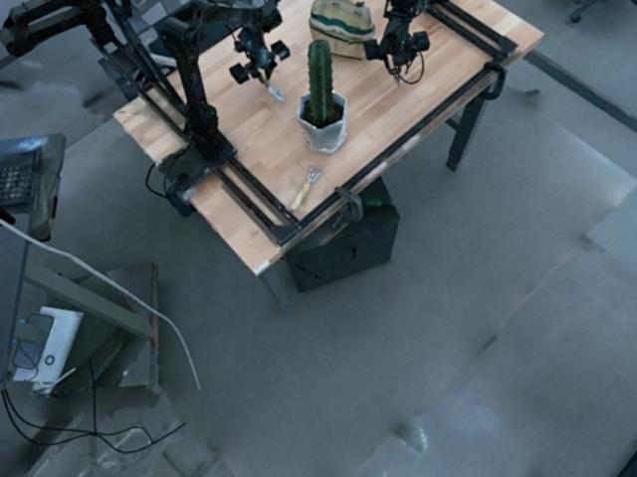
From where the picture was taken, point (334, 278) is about 2.07 m away.
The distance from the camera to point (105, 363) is 1.90 m.
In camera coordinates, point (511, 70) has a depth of 2.49 m.
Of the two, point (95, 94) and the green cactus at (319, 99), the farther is point (95, 94).
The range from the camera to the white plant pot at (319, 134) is 1.26 m.
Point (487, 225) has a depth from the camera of 2.16 m.
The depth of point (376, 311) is 2.04 m.
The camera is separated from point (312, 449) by 1.84 m.
